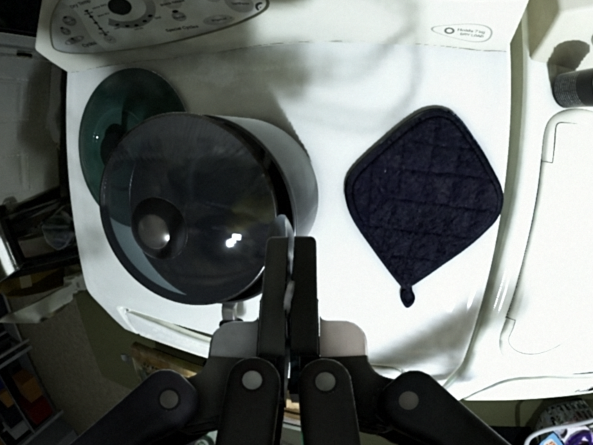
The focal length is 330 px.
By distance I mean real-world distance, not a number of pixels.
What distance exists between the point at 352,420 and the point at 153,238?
0.226m

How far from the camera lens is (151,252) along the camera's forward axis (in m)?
0.256

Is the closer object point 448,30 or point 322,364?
point 322,364

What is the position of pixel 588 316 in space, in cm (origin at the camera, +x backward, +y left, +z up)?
(-32.8, -41.8, -15.1)

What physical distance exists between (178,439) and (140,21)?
409mm

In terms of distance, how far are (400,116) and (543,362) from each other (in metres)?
0.416

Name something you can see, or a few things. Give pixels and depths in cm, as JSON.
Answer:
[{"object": "dark potholder", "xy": [421, 203], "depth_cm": 34.5}, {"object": "glass lid", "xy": [205, 239], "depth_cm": 27.8}]

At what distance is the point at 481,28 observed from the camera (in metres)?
0.252

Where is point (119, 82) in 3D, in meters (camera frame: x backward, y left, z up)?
(-0.400, 0.262, 0.199)

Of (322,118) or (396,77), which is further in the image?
(322,118)

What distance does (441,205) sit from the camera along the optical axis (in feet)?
1.114

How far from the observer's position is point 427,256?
359 mm

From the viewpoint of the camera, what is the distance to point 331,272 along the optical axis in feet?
1.341

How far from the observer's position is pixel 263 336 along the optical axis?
2.98 inches

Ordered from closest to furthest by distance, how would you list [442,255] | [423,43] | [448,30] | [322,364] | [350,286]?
[322,364], [448,30], [423,43], [442,255], [350,286]

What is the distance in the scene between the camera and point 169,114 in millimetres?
268

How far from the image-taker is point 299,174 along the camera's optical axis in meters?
0.304

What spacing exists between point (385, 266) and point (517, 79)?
11.22 inches
